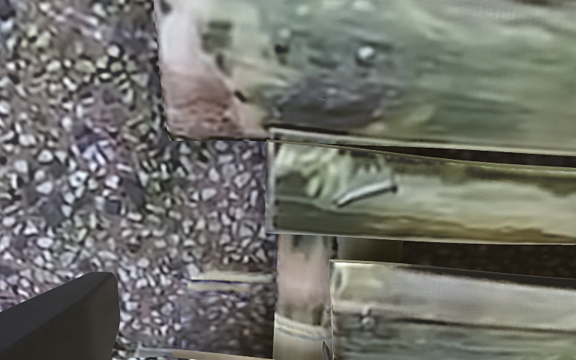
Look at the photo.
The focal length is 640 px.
**What's the range from the camera to the spot at [335, 272]?**
16.6 centimetres

**Less than 6.3 centimetres between the lens and the spot at [496, 46]? True or false?**
false

**Is the spot at [363, 313] or is the spot at [559, 263] the farther one from the camera?**
the spot at [559, 263]

